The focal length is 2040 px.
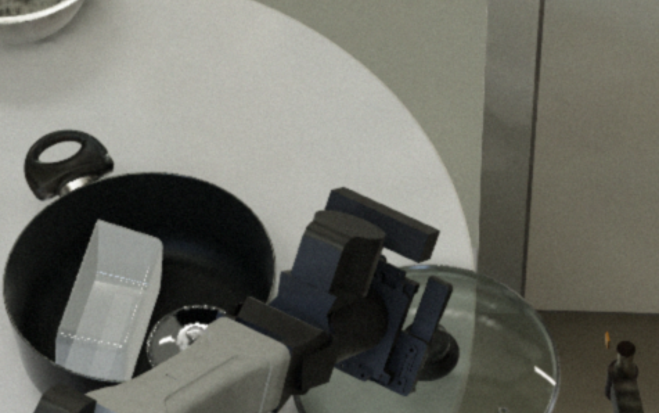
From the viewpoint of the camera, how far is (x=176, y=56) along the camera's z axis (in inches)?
85.01

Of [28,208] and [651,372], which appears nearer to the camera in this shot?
[28,208]

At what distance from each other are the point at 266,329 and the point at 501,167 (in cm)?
114.7

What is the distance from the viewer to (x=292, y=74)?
7.011 feet

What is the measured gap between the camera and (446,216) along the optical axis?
200.1 cm

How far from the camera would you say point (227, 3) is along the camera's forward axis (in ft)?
7.251

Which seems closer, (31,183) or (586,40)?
(31,183)

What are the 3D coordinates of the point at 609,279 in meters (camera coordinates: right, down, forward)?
(0.381, 0.099, 2.760)

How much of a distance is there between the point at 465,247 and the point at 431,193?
7.7 cm

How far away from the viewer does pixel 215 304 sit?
6.343ft

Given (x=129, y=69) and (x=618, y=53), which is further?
(x=618, y=53)

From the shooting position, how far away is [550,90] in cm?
249.2

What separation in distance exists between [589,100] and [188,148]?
634mm

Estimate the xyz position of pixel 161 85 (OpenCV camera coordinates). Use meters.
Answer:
(-0.175, -0.126, 2.132)

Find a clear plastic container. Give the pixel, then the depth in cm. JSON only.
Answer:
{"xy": [101, 315], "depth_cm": 182.3}

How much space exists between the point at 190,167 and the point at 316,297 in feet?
1.773

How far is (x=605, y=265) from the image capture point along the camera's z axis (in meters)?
2.738

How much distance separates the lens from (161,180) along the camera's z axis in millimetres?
1913
